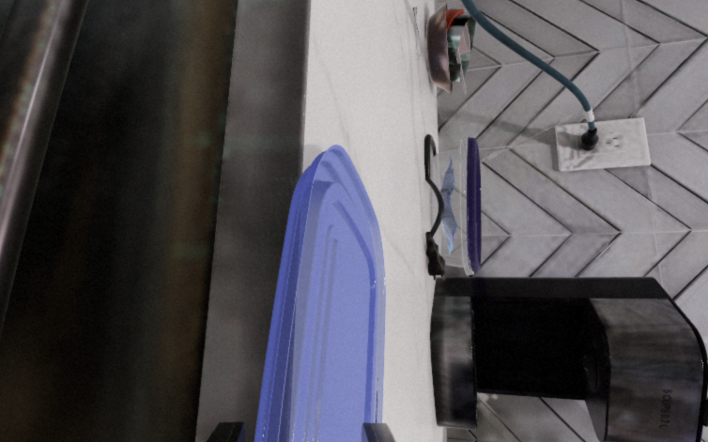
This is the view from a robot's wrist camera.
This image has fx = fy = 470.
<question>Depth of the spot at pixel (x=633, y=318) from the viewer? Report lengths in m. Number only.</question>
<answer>0.506</answer>
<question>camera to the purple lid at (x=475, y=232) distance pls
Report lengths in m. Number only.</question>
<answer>0.562</answer>
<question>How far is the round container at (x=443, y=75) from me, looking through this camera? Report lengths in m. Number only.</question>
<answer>0.667</answer>
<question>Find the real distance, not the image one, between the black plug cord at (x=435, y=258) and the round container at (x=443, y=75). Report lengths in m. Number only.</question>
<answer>0.284</answer>
